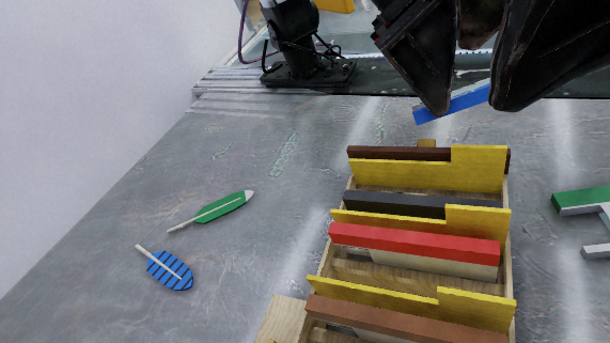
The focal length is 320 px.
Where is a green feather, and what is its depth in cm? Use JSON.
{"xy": [220, 207], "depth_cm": 45.9}
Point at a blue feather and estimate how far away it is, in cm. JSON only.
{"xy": [162, 261], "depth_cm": 41.9}
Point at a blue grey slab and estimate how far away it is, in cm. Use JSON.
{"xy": [479, 91], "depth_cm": 27.5}
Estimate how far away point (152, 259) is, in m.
0.425
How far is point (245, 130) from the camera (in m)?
0.586
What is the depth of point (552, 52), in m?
0.106
